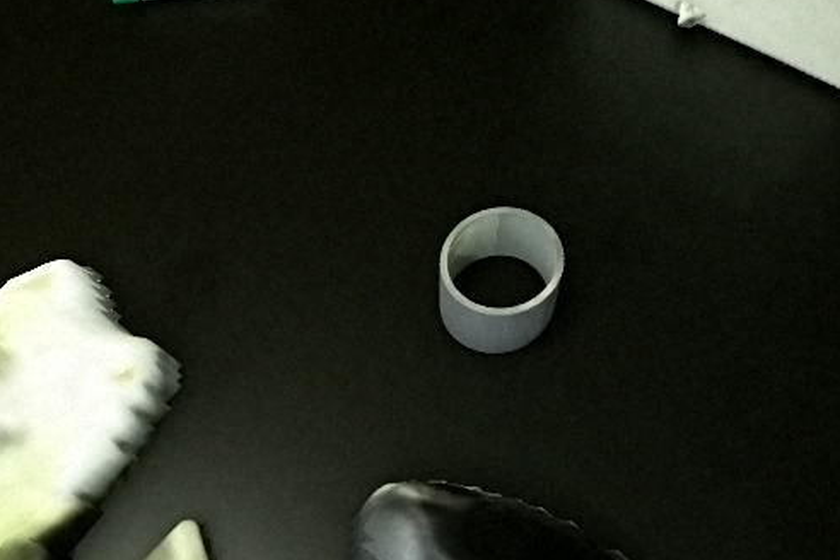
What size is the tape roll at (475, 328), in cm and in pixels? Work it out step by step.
Physical size ≈ 10.3 cm
Edges: (501, 207), (501, 353)
Apparent size = 353 − 207 = 146 px
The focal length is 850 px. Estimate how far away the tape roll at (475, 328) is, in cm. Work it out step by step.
Distance from the camera = focal length × physical size / apparent size = 850 × 10.3 / 146 = 60.0 cm
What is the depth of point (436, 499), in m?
0.515
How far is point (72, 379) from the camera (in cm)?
55.8
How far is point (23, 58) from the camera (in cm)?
82.7
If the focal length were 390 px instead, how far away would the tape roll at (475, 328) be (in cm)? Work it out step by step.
Distance from the camera = focal length × physical size / apparent size = 390 × 10.3 / 146 = 27.5 cm
